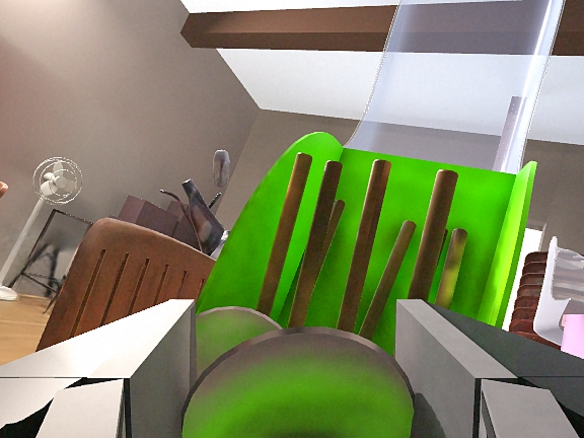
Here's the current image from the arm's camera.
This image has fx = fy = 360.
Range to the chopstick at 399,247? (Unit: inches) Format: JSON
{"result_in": 7.3}
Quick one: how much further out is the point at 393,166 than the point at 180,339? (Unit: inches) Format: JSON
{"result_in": 5.5}
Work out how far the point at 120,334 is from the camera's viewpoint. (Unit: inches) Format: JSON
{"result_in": 2.6}
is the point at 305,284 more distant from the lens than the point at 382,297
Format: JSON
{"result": false}
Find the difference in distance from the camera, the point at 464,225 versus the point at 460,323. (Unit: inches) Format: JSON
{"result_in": 4.6}
